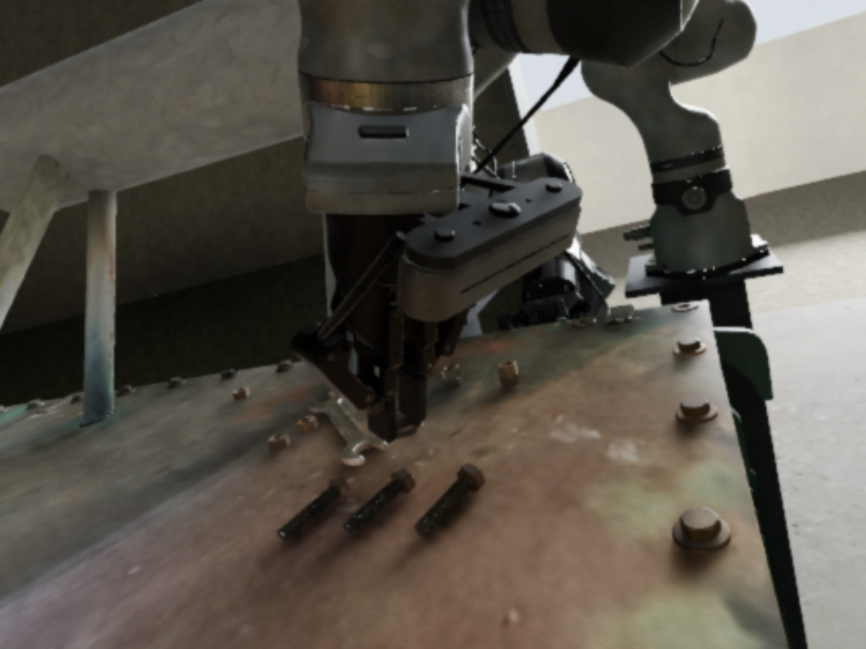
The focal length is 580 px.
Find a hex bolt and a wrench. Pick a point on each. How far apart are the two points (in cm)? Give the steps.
Hex bolt: pixel (380, 498), depth ~ 33.1 cm
Wrench: pixel (362, 443), depth ~ 41.9 cm
Gap in the image plane ~ 2.7 cm
Depth gap = 41.9 - 33.1 = 8.8 cm
Straight-line distance = sqrt(gap in the image plane**2 + depth gap**2) = sqrt(2.7**2 + 8.8**2) = 9.2 cm
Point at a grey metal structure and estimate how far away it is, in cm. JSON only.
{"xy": [155, 126], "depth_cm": 63.6}
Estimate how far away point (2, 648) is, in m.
0.304
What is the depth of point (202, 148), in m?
0.661
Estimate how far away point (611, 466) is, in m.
0.320
